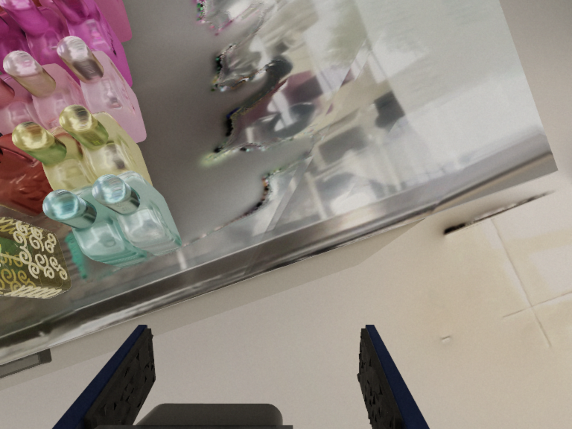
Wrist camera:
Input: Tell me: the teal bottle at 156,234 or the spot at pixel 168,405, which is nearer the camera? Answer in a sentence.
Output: When the teal bottle at 156,234 and the spot at pixel 168,405 are compared by distance to the camera, the closer is the spot at pixel 168,405.
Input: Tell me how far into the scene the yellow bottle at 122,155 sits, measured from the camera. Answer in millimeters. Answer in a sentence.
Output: The camera's distance to the yellow bottle at 122,155 comes out to 305 mm.
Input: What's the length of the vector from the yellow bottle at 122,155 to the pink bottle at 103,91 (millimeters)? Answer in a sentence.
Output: Going straight from the yellow bottle at 122,155 to the pink bottle at 103,91 covers 58 mm.
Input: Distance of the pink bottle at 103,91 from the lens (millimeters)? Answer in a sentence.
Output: The distance between the lens and the pink bottle at 103,91 is 311 mm.
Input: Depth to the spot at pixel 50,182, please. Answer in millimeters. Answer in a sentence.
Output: The camera's distance to the spot at pixel 50,182 comes out to 293 mm.
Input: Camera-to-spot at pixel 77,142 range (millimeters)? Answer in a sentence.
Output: The spot at pixel 77,142 has a depth from the camera of 316 mm.
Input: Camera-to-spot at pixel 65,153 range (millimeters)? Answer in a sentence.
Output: From the lens, the spot at pixel 65,153 is about 293 mm away.
